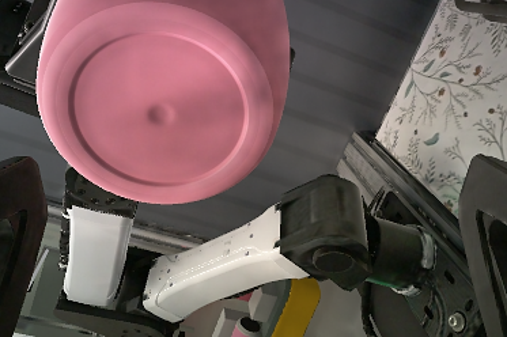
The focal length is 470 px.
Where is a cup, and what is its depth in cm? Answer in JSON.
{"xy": [204, 101], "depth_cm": 11.3}
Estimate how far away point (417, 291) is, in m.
0.45
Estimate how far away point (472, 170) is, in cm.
9.8
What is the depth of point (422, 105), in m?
0.59
